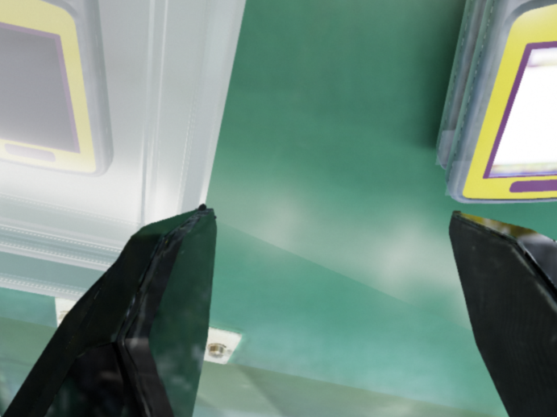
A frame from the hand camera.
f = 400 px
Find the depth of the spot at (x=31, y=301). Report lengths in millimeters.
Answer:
approximately 228 mm
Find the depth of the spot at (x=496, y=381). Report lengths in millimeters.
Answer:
approximately 77 mm
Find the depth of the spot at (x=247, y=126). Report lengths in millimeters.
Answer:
approximately 139 mm
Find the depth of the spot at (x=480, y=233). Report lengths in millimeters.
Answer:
approximately 84 mm
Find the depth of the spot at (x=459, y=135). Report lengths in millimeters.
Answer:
approximately 112 mm
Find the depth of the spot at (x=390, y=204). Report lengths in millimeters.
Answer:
approximately 161 mm
